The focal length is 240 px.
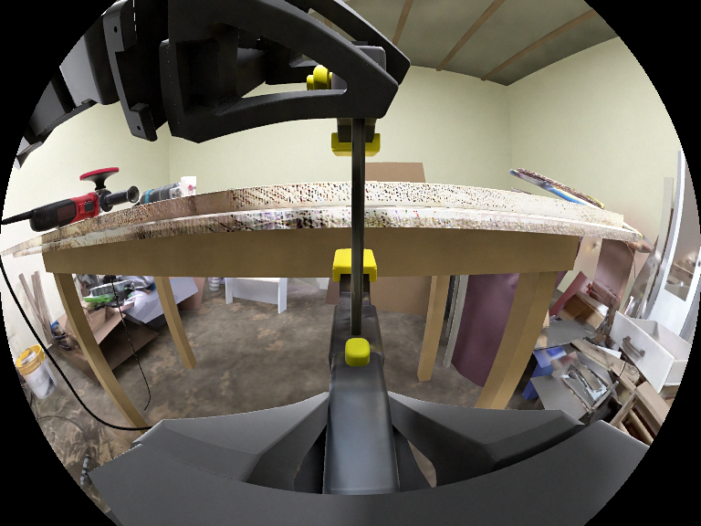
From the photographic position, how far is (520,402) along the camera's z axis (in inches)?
34.06

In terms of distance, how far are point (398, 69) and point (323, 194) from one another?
12.2 cm

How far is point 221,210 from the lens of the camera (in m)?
0.195

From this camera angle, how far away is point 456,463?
1.01 inches

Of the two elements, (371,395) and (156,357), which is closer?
(371,395)

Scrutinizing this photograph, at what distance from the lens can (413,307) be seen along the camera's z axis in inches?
70.46

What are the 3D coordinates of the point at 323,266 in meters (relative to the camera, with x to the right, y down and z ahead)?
(-0.037, 0.004, 0.328)

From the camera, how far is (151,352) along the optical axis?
1202mm

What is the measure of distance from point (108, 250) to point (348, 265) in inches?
20.60

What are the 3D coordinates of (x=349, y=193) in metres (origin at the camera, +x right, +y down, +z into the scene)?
(-0.001, -0.057, 0.193)

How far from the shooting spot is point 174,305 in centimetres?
105.0

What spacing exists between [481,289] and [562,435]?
1208 millimetres

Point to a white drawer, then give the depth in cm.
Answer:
(615, 332), 66.1 cm

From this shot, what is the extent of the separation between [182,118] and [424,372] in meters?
1.291

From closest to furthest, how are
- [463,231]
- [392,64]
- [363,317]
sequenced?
[392,64] → [363,317] → [463,231]

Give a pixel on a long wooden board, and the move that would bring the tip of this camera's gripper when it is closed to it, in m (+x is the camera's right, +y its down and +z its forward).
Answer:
[183,209], offset (-0.164, -0.111, 0.104)

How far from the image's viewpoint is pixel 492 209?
0.650ft

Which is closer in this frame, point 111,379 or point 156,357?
point 111,379

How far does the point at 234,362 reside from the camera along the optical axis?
49.05 inches
